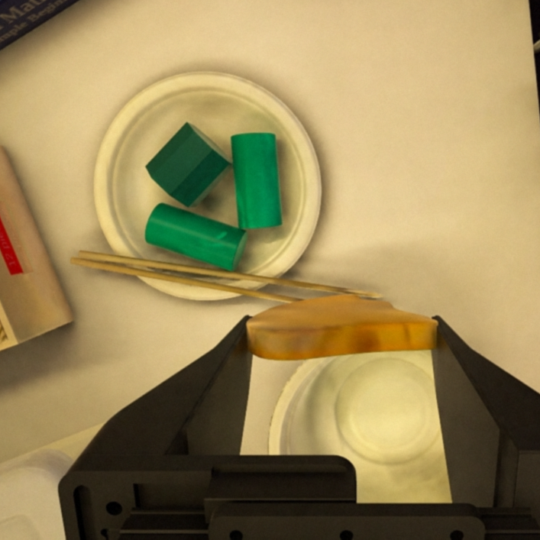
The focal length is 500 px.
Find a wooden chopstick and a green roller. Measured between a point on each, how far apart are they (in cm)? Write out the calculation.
Wooden chopstick: pixel (97, 256), depth ≈ 33.0 cm
Green roller: pixel (263, 197), depth ≈ 31.6 cm
Difference in the image plane ≈ 11.8 cm
Depth difference = 33.0 − 31.6 = 1.4 cm
Straight-line distance = √(difference in the image plane² + depth difference²) = √(11.8² + 1.4²) = 11.9 cm
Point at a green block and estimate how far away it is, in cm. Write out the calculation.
Location: (195, 152)
Edges: (165, 144), (212, 188)
Size in pixels = √((212 − 165)² + (188 − 144)²) = 64 px
Physical size ≈ 4.0 cm
Distance = focal length × physical size ÷ size in pixels = 500 × 4.0 ÷ 64 = 31.2 cm
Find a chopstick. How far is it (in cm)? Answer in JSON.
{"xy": [265, 295], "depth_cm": 33.1}
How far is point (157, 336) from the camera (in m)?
0.357
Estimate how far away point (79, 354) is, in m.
0.359
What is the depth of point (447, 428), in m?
0.160
